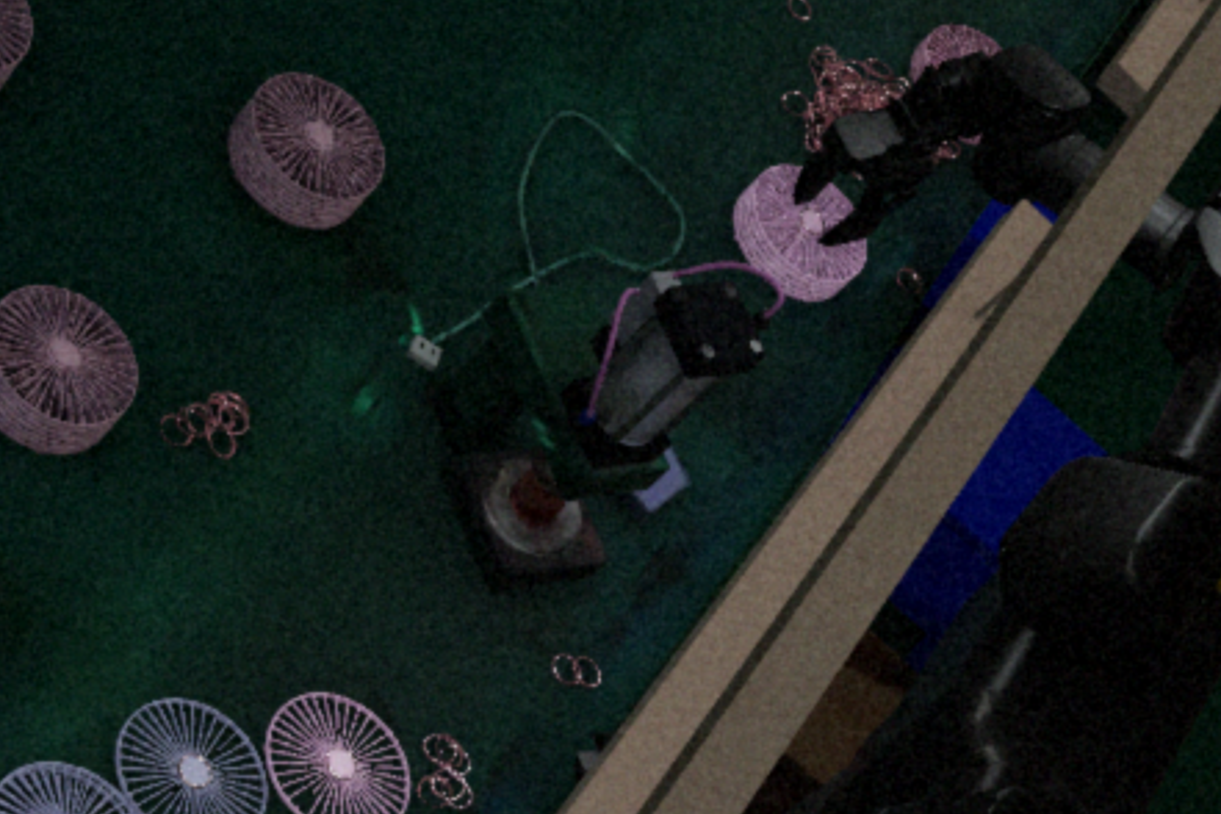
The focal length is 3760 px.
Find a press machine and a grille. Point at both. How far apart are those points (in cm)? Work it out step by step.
Press machine: at (707, 330), depth ≈ 321.8 cm
Grille: at (65, 353), depth ≈ 323.3 cm
Gap across the image ≈ 55.2 cm
Depth gap = 323.3 − 321.8 = 1.5 cm
Straight-line distance = √(gap across the image² + depth gap²) = √(55.2² + 1.5²) = 55.2 cm
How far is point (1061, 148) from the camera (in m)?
3.584
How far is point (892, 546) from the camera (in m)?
2.193
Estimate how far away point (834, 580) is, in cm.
215.5
